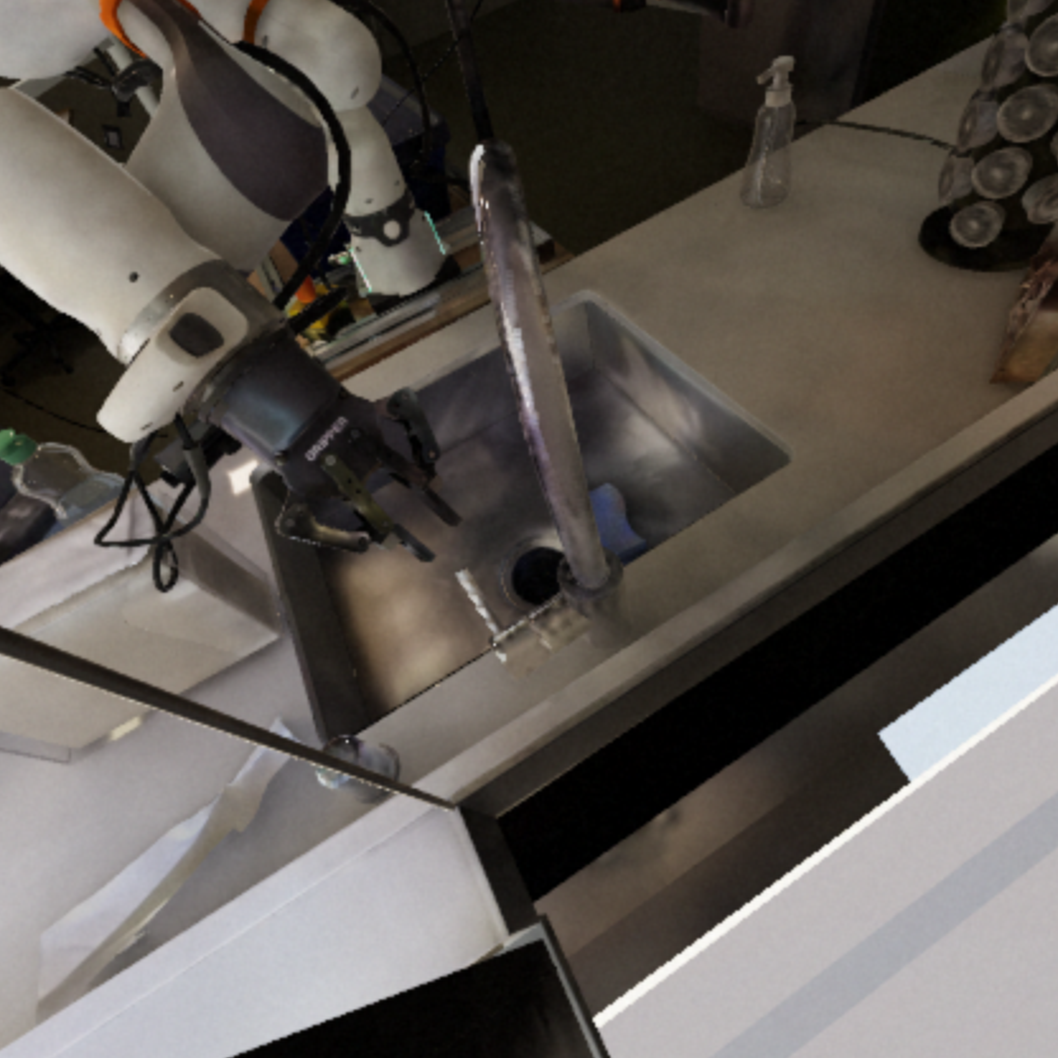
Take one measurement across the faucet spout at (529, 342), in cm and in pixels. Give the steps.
Real size ≈ 29.6 cm
Endpoints: (483, 140), (585, 589)
Apparent size = sqrt((585 - 483)^2 + (589 - 140)^2) = 460 px
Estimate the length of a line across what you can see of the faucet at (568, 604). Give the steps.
Real size ≈ 8.0 cm
Endpoints: (531, 611), (628, 594)
Apparent size = sqrt((628 - 531)^2 + (611 - 594)^2) = 98 px
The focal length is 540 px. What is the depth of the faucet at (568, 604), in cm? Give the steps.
Depth = focal length * real size / apparent size = 540 * 8.0 / 98 = 44.1 cm
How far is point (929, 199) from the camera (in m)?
0.772
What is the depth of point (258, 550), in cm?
66.7
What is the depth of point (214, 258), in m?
0.326
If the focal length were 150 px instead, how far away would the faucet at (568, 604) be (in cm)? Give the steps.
Depth = focal length * real size / apparent size = 150 * 8.0 / 98 = 12.2 cm
